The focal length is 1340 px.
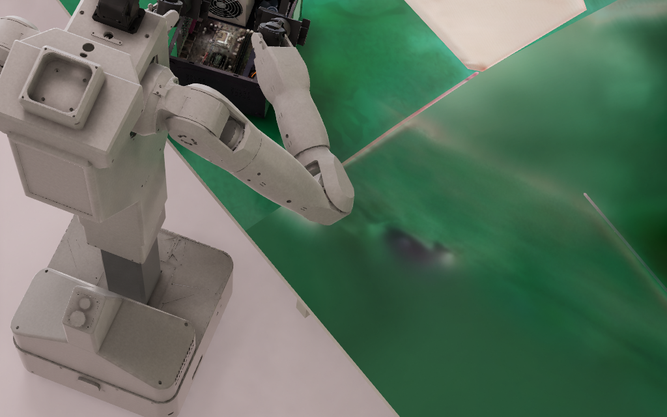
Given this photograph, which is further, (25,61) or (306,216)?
(306,216)

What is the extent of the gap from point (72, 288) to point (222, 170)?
21.98 inches

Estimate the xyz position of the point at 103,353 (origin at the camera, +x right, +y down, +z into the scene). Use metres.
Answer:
(-0.611, 0.384, 3.548)

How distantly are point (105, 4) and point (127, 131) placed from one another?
27.6 cm

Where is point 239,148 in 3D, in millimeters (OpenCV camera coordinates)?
(-201, -127, 2857)

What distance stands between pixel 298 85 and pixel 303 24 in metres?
0.266

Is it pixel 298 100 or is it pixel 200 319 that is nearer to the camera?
pixel 298 100

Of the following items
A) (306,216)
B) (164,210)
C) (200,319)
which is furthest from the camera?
(200,319)

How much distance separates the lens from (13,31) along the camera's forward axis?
9.310 ft

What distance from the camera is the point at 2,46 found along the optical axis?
2.818m

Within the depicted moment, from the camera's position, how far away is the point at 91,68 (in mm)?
2586

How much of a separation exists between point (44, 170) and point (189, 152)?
30.28 inches

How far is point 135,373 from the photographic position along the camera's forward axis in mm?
3593

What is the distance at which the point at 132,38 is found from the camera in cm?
277.7

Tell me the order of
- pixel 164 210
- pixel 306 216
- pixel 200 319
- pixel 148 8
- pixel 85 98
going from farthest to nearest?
1. pixel 200 319
2. pixel 164 210
3. pixel 148 8
4. pixel 306 216
5. pixel 85 98

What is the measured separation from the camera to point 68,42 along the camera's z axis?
8.769 feet

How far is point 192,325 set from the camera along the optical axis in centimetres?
372.1

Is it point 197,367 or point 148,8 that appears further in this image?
point 197,367

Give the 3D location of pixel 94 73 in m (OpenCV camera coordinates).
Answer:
(-0.462, -0.260, 2.583)

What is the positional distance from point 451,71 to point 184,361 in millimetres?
1083

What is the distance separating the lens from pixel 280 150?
294.3cm

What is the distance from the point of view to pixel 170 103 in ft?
9.166

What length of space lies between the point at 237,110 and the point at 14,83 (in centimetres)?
48.2
